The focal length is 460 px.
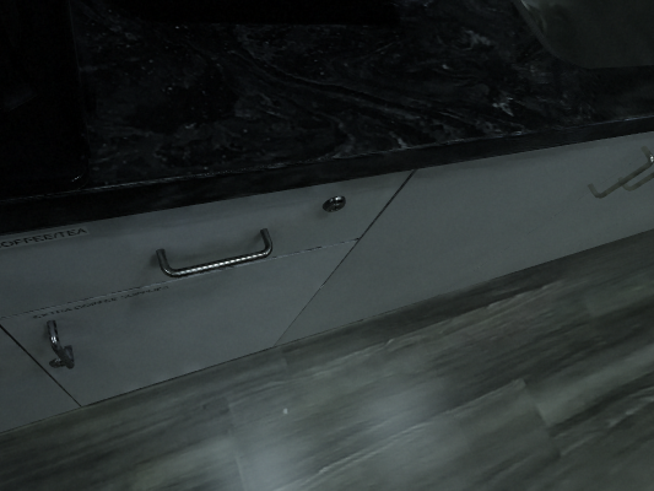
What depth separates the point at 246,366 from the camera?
1092 millimetres

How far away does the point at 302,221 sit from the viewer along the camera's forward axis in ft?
1.588

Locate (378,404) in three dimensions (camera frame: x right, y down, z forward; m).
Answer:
(0.129, 0.395, 1.148)

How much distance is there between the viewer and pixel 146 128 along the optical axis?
32.9 cm

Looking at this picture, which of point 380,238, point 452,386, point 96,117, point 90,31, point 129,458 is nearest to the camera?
point 96,117

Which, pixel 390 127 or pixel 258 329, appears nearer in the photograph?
pixel 390 127

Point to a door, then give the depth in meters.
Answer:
(5, 386), 0.618 meters

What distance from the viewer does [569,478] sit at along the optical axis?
1217 mm

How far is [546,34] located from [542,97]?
466 mm

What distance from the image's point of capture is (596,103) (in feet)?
1.725

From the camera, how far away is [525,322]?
140.1 cm

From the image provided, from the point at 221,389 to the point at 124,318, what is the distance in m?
0.556

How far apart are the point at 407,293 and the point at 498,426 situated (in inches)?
18.69

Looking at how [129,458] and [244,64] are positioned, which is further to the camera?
[129,458]

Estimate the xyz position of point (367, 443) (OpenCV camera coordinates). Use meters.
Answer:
(0.097, 0.470, 1.098)

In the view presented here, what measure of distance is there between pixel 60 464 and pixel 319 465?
52.3cm

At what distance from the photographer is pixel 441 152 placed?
1.421 feet

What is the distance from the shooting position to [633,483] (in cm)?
126.9
